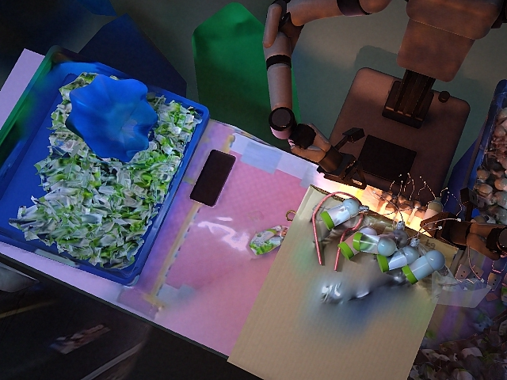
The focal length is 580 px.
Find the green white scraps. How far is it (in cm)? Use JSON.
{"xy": [126, 218], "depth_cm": 159.1}
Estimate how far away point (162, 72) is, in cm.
231.9
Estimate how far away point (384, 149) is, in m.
2.240
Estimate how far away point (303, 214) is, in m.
1.154
